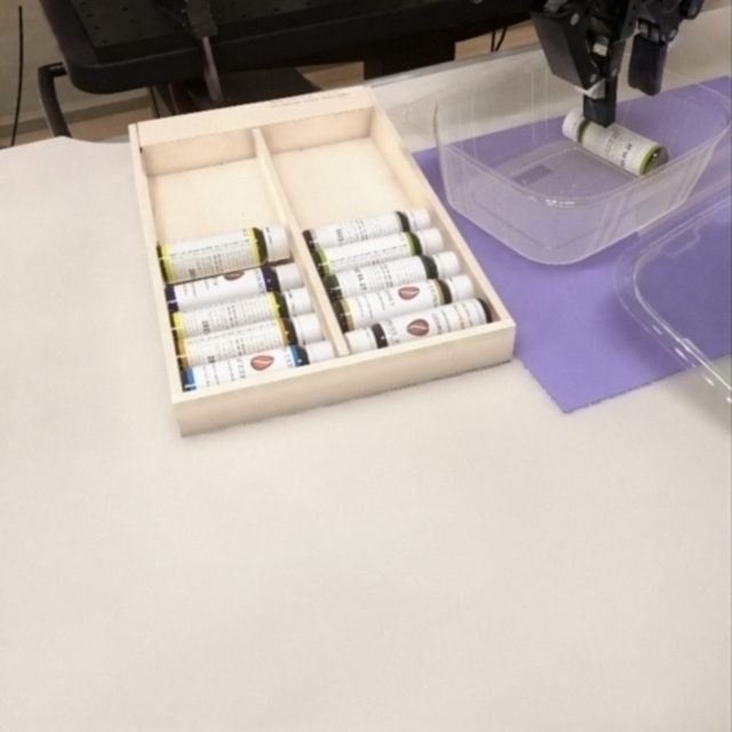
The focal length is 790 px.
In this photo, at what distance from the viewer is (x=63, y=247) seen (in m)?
0.513

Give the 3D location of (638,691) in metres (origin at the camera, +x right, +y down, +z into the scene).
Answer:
(0.105, 0.125, 0.303)

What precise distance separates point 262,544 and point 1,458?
0.472 ft

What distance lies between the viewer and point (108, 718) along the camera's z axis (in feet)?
0.987

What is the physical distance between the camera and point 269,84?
1.257m

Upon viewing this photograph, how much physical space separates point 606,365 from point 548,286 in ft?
0.228

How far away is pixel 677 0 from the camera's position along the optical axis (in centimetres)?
46.7

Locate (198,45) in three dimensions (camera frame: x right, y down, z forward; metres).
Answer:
(-0.141, -0.270, 0.664)

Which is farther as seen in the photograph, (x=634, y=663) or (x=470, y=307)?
(x=470, y=307)

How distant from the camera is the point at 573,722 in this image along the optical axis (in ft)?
0.970

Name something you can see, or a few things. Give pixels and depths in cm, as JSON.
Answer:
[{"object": "white bottle", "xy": [246, 243], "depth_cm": 47.1}]

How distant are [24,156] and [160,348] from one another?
0.837 feet

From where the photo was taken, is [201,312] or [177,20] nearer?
[201,312]

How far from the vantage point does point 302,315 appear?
43.4cm

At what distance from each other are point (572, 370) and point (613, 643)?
15.1 centimetres

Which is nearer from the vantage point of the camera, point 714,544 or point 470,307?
point 714,544

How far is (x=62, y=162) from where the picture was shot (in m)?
0.587

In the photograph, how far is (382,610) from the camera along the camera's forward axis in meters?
0.329
